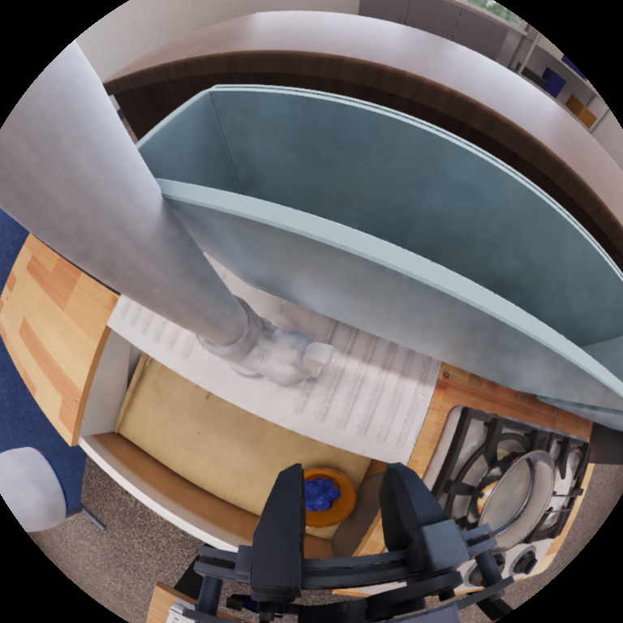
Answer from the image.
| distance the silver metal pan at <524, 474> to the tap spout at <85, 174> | 30.7 cm. |
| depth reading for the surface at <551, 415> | 17.8 cm. |
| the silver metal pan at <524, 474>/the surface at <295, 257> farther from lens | The silver metal pan at <524, 474>. |
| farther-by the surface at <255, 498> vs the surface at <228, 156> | 14.9 cm. |
